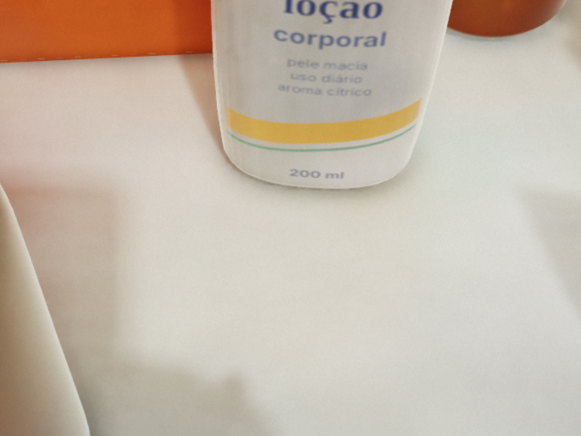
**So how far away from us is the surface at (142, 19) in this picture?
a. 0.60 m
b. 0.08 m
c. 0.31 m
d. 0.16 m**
c. 0.31 m

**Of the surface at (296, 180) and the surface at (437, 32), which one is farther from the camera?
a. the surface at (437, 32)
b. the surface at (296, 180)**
b. the surface at (296, 180)

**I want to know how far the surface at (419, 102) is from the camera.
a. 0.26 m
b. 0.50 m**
a. 0.26 m

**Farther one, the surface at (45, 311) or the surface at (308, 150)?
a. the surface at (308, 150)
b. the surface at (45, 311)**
a. the surface at (308, 150)

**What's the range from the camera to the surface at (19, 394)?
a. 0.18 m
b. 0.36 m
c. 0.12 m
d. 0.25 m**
a. 0.18 m

